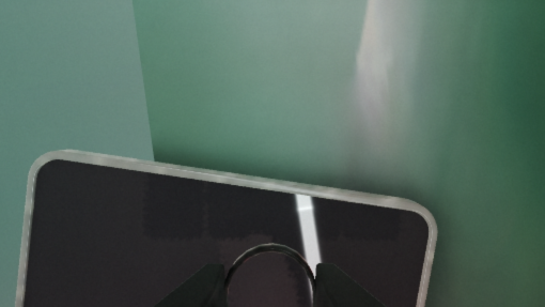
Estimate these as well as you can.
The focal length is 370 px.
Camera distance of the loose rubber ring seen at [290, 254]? 8.5 centimeters.
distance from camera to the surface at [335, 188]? 14.7 centimeters.
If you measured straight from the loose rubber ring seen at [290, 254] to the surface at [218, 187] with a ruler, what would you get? 6.2 centimeters.
